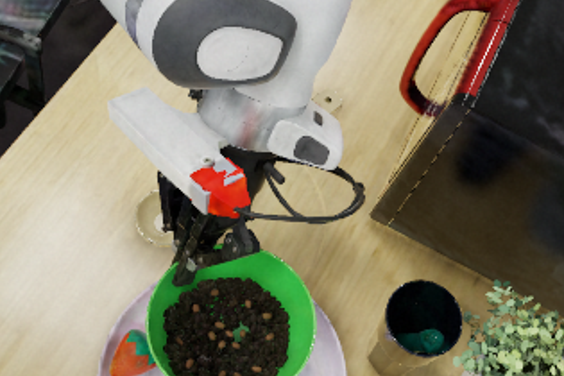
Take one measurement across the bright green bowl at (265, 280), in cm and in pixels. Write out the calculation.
True span ≈ 15.8 cm
Edges: (148, 342), (316, 317)
Span in pixels = √((316 - 148)² + (342 - 317)²) = 170 px
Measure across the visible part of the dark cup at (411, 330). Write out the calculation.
True span ≈ 7.1 cm
Edges: (385, 304), (438, 357)
Span in pixels = √((438 - 385)² + (357 - 304)²) = 75 px
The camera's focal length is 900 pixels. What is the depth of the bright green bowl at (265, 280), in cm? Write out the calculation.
Depth = focal length · true span / span in pixels = 900 · 15.8 / 170 = 83.6 cm
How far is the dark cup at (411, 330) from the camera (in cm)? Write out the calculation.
Depth = focal length · true span / span in pixels = 900 · 7.1 / 75 = 85.2 cm
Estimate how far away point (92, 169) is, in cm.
97.9
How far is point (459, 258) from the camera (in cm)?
101.3
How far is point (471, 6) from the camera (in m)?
0.861
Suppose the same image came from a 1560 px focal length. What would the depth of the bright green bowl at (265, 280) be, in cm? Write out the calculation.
Depth = focal length · true span / span in pixels = 1560 · 15.8 / 170 = 145.0 cm
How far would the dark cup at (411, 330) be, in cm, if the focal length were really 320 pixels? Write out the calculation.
Depth = focal length · true span / span in pixels = 320 · 7.1 / 75 = 30.3 cm
